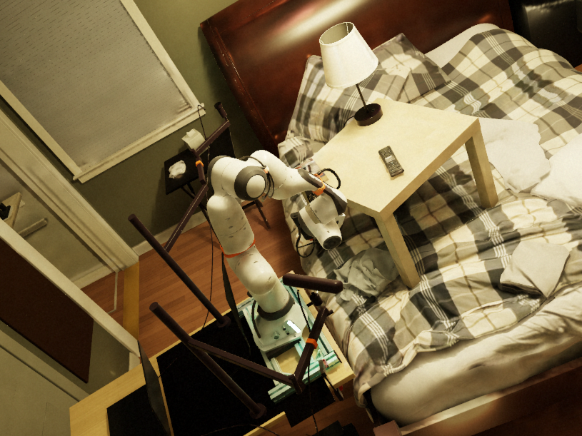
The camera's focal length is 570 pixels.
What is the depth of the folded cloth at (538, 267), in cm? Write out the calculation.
Physical size ~ 18.7 cm
Opposite edges: (510, 259), (562, 274)
Apparent size = sqrt((562 - 510)**2 + (274 - 259)**2) = 54 px
Distance from the camera = focal length * physical size / apparent size = 570 * 18.7 / 54 = 197.4 cm
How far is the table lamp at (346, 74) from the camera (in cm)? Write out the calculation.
Physical size ~ 19.5 cm
Opposite edges: (325, 78), (374, 71)
Apparent size = sqrt((374 - 325)**2 + (78 - 71)**2) = 49 px
Distance from the camera = focal length * physical size / apparent size = 570 * 19.5 / 49 = 226.8 cm
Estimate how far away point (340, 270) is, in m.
2.45
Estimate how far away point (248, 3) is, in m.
3.34
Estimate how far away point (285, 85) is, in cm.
341.4
